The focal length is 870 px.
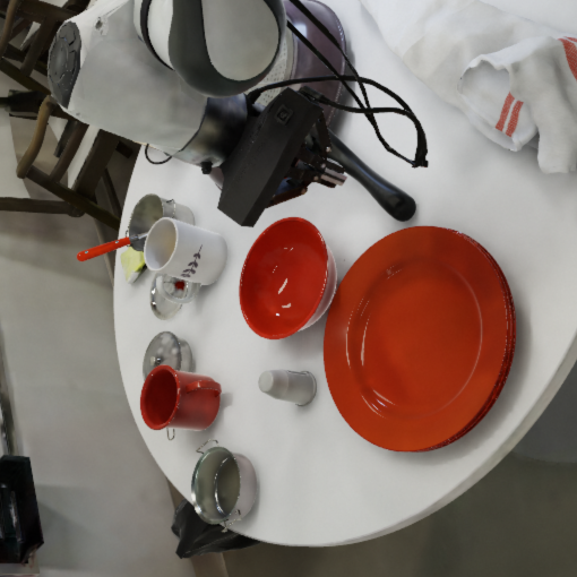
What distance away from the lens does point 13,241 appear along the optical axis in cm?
251.2

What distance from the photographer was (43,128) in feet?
7.051

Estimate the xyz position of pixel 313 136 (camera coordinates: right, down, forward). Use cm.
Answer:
(2.7, -16.1, 91.4)

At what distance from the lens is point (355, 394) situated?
1.026 m

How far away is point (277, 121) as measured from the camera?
77.2cm

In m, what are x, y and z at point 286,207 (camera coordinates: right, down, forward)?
(-0.003, -0.115, 1.223)

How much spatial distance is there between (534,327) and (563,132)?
7.89 inches

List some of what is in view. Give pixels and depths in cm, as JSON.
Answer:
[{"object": "white cloth", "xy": [473, 45], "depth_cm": 97.8}, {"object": "silver metal container", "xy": [221, 468], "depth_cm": 120.4}, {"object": "red mug", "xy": [163, 406], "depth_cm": 125.6}, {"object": "red bowl", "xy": [284, 303], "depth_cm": 117.1}]

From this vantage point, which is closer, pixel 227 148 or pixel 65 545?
pixel 227 148

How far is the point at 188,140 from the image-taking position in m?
0.786

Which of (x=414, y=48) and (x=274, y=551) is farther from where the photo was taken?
(x=274, y=551)

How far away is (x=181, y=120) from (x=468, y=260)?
363 mm

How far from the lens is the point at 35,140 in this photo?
217.1cm

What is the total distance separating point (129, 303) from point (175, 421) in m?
0.328

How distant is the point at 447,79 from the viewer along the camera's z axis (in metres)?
1.011

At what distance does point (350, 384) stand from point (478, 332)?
6.89 inches

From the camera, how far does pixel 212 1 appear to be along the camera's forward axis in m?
0.640

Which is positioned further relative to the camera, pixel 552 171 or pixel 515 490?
pixel 515 490
